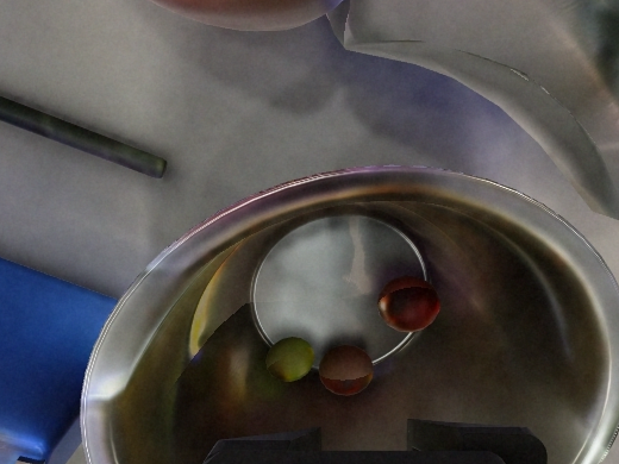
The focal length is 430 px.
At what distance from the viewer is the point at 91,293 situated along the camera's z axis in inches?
8.75

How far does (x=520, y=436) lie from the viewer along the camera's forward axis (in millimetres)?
93

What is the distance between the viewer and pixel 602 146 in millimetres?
112

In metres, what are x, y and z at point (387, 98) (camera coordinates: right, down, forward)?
(0.037, -0.062, 0.203)

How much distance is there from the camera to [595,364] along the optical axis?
0.443ft

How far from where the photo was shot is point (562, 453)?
0.495ft

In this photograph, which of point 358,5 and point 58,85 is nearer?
point 358,5

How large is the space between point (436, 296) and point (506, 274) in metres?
0.048

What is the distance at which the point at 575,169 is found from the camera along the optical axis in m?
0.132

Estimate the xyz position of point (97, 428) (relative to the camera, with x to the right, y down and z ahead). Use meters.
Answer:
(-0.062, 0.059, 0.128)

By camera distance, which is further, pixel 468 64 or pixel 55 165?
pixel 55 165

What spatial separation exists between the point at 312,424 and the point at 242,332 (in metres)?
0.062

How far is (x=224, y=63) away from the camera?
0.196 metres

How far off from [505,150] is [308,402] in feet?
0.558

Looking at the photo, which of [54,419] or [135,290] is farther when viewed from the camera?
[54,419]

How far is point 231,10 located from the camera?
0.122 m

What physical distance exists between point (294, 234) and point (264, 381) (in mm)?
81
